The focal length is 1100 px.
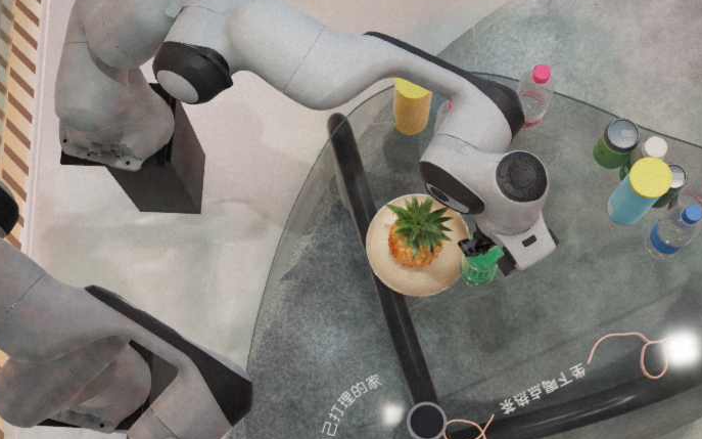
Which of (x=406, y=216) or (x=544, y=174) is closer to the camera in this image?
(x=544, y=174)

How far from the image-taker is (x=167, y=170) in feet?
7.120

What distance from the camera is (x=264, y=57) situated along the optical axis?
1462 mm

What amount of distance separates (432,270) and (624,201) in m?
0.365

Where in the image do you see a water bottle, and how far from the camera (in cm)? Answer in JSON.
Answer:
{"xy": [533, 99], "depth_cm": 195.6}

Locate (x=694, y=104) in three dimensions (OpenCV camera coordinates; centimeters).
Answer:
(78.1, -26.0, 253.3)

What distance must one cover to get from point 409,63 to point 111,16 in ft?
1.440

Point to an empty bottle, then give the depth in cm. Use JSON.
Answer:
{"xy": [689, 223], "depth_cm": 184.6}

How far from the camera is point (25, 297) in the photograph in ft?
4.311

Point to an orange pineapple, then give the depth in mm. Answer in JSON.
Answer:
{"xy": [417, 246], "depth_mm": 1900}

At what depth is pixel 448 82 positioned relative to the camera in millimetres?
1526

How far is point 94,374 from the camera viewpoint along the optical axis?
1.663 m

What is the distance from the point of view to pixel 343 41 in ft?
4.857

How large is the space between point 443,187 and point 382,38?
0.723ft

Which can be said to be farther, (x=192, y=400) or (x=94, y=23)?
(x=94, y=23)

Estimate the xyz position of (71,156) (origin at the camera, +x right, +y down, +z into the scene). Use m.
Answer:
(-0.541, -0.122, 2.106)

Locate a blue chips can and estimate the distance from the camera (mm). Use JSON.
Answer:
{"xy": [647, 172], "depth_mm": 1881}

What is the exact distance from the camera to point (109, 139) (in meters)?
2.030

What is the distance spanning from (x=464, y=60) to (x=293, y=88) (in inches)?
45.77

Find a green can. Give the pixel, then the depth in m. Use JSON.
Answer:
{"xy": [608, 157], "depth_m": 2.030}

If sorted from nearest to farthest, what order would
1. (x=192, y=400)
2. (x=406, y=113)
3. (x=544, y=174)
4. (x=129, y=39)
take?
1. (x=192, y=400)
2. (x=544, y=174)
3. (x=129, y=39)
4. (x=406, y=113)

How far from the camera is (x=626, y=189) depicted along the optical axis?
1915mm
